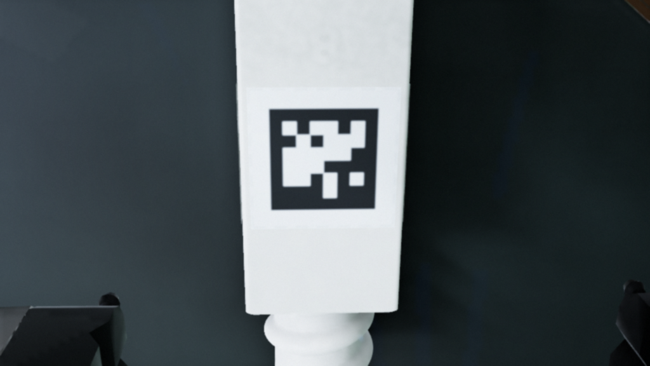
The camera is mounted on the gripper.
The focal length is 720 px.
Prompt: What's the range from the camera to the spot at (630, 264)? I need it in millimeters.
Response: 174 millimeters from the camera.

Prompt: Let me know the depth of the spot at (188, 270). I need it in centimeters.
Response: The depth is 16.9 centimeters.

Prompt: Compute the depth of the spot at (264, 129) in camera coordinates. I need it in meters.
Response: It's about 0.126 meters away.

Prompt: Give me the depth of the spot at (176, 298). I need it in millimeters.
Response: The camera is 172 millimeters from the spot at (176, 298).

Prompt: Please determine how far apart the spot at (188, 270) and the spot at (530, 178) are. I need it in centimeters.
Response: About 8.3 centimeters.

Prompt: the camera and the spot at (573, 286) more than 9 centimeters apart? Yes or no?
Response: yes

